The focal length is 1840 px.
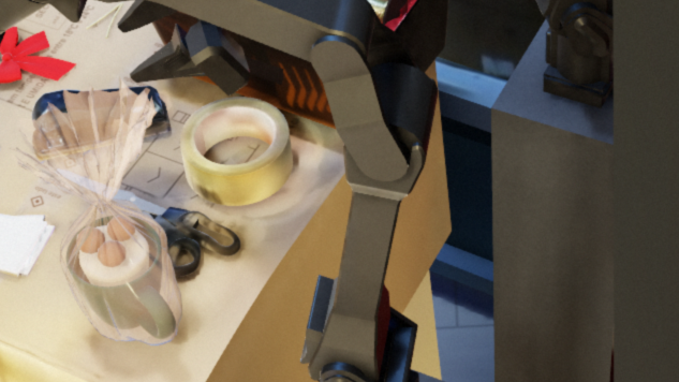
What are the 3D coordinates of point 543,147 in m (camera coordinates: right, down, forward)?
(0.201, -0.043, 1.825)

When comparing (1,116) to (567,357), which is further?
(567,357)

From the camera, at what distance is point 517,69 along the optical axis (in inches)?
72.96

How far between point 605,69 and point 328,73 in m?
0.619

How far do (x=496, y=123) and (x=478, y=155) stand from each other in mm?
700

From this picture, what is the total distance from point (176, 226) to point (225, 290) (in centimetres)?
8.7

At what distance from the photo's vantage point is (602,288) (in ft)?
6.363

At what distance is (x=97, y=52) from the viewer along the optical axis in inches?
75.28

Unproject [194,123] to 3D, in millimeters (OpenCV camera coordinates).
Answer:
(-139, -64, 1772)

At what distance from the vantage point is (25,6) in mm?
1224

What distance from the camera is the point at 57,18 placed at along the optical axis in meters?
1.949

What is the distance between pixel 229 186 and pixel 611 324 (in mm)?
488

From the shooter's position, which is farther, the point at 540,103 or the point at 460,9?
the point at 460,9

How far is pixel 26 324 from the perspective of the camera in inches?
66.00

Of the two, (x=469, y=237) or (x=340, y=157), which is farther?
(x=469, y=237)

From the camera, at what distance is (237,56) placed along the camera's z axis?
159.4cm

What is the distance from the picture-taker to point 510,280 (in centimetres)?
200.5
